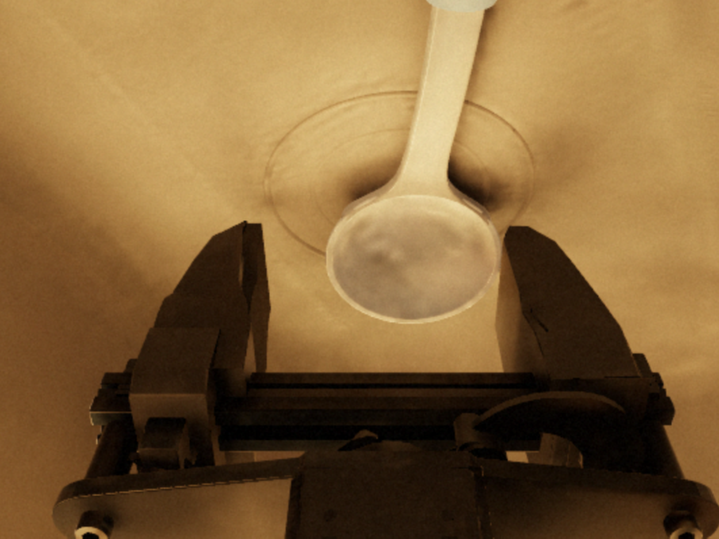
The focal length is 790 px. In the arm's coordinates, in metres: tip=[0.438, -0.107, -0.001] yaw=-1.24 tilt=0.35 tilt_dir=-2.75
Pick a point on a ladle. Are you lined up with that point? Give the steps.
Ladle: pixel (451, 237)
Going straight down, the gripper lands at: (381, 242)
Offset right in the picture: about 0.016 m
Offset up in the picture: about 0.001 m
Picture right, in the arm's axes = (cos(yaw), sin(yaw)) = (cos(-1.24), sin(-1.24)) = (0.325, -0.946)
Picture up, in the arm's axes = (-sin(yaw), cos(yaw)) = (0.946, 0.325)
Move = offset right * picture right + offset up * picture up = 0.016 * (0.325, -0.946) + 0.001 * (0.946, 0.325) = (0.006, -0.015) m
Goal = tip + move = (0.438, -0.107) + (0.006, -0.015) = (0.444, -0.122) m
Distance to move = sqrt(0.006^2 + (-0.015)^2) = 0.016 m
Lined up (within 0.02 m)? 0.016 < 0.02, so yes
